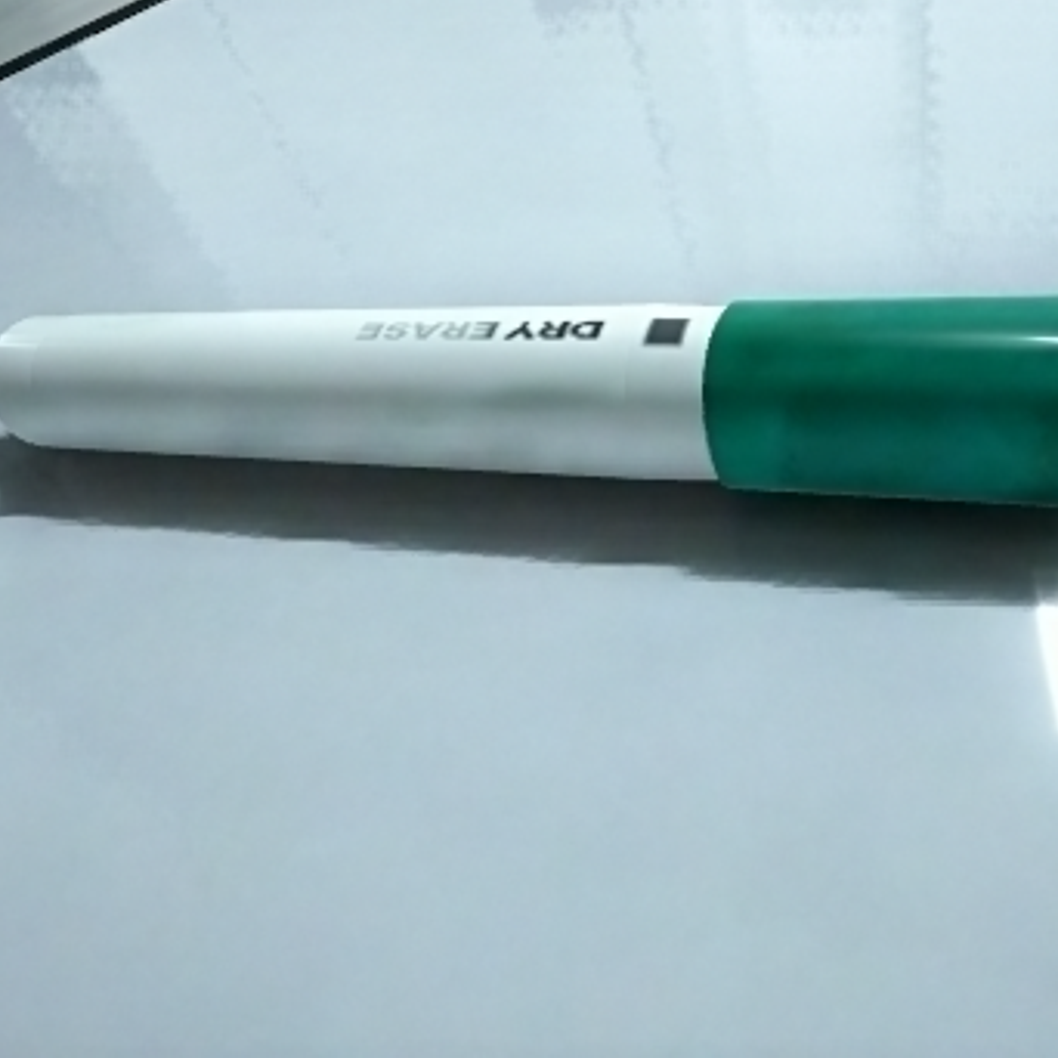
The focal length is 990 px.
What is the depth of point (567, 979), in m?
0.072
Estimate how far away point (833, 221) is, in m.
0.138
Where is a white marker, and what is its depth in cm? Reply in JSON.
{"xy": [604, 400], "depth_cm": 9.8}
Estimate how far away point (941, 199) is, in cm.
13.5
